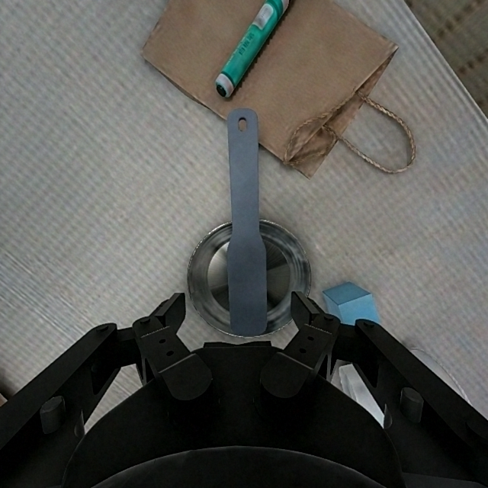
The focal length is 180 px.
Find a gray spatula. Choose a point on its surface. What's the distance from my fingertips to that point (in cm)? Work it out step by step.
Where the fingertips would meet: pixel (238, 300), depth: about 14.8 cm
Gray spatula: pixel (246, 252), depth: about 16.6 cm
Forward = object depth - fingertip depth = 16.6 - 14.8 = 1.8 cm
Right of the fingertips: about 0.7 cm
Down from the fingertips: about -3.9 cm
Total distance = sqrt(forward^2 + right^2 + down^2) = sqrt(1.8^2 + 0.7^2 + (-3.9)^2) = 4.4 cm
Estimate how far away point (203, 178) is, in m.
0.190
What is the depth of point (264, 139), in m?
0.179
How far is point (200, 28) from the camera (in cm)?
16.6
